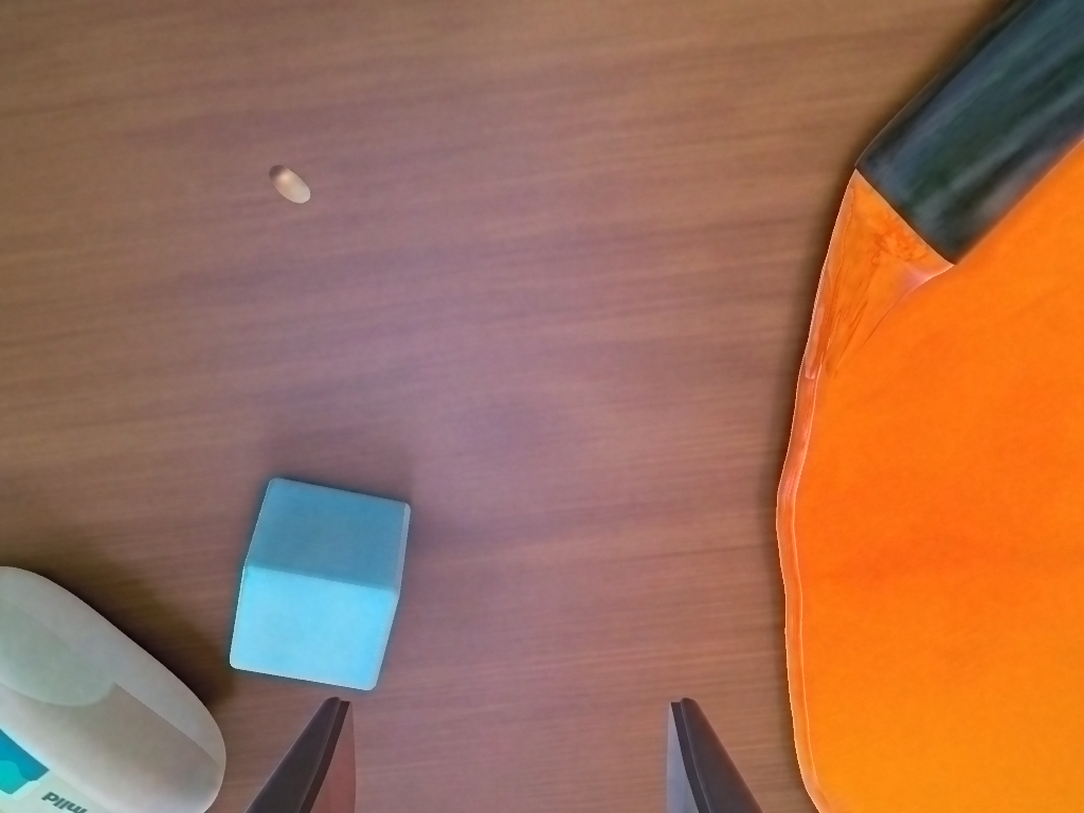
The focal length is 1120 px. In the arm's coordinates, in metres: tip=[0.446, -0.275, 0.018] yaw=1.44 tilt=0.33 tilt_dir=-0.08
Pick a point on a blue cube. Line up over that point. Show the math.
Blue cube: pixel (341, 543)
Where the gripper would land: (514, 398)
Error right in the picture ≈ -0.028 m
Error up in the picture ≈ -0.019 m
Picture right, in the arm's axes = (cos(yaw), sin(yaw)) = (cos(1.44), sin(1.44)) = (0.130, 0.991)
Picture up, in the arm's axes = (-sin(yaw), cos(yaw)) = (-0.991, 0.130)
Move = error right × picture right + error up × picture up = -0.028 × (0.130, 0.991) + (-0.019) × (-0.991, 0.130) = (0.015, -0.030) m
Goal = tip + move = (0.446, -0.275) + (0.015, -0.030) = (0.461, -0.305) m
Distance to move = √(0.015² + (-0.030)²) = 0.034 m
Lined up before moving (within 0.02 m)? 0.034 ≥ 0.02, so no
